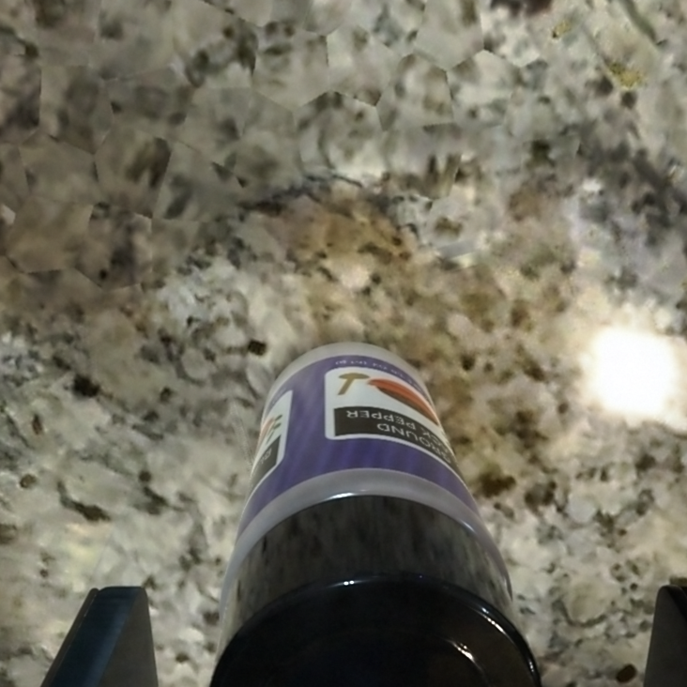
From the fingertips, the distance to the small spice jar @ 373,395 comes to 5 centimetres.
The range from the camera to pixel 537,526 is 21 centimetres.
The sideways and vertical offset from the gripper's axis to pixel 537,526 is 5 centimetres to the right and 4 centimetres down.
